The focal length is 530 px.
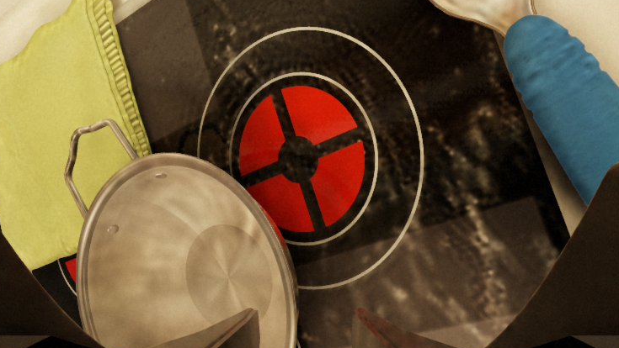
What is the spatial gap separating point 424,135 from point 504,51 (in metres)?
0.03

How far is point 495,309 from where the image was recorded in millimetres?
152

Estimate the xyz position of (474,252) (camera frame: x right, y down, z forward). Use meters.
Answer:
(0.048, 0.023, 0.154)

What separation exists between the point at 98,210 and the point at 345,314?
94 millimetres

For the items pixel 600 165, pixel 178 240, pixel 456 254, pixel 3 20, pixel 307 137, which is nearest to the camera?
pixel 600 165

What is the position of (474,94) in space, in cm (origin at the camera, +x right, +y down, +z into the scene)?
(4.7, -2.3, 15.2)

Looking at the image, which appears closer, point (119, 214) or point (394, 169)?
point (394, 169)

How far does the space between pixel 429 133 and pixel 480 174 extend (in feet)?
0.06

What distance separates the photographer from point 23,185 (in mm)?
250

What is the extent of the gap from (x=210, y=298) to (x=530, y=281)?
11.6 centimetres

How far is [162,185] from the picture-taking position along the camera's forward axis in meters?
0.19

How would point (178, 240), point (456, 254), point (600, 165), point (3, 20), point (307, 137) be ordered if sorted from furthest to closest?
point (3, 20) → point (178, 240) → point (307, 137) → point (456, 254) → point (600, 165)

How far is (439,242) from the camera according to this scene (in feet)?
0.52

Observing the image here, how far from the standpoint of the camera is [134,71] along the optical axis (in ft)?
0.71

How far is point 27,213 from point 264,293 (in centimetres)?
13.3

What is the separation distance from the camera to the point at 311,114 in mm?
178

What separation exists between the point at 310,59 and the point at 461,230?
7.4 centimetres

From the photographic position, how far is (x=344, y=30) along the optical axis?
0.17 meters

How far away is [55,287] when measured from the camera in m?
0.25

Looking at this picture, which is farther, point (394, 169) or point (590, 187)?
point (394, 169)

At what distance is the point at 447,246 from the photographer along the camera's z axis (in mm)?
158

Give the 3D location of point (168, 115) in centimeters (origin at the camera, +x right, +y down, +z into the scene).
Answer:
(-5.6, -2.3, 21.0)

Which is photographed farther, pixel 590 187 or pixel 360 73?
pixel 360 73
